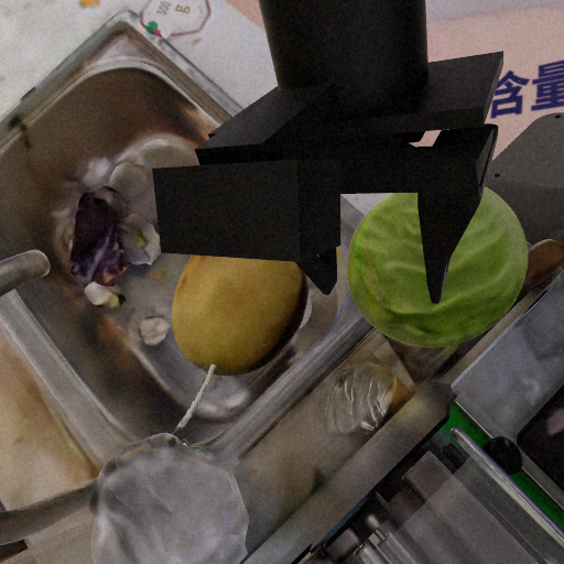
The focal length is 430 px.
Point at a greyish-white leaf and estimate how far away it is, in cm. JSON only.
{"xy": [148, 246], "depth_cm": 68.0}
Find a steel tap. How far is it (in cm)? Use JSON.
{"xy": [20, 528], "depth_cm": 25.7}
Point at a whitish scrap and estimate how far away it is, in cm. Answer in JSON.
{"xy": [151, 335], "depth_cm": 63.1}
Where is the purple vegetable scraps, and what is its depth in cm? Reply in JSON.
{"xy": [98, 260], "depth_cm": 66.0}
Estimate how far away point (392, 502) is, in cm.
25.4
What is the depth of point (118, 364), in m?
0.564
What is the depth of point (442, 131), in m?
0.177
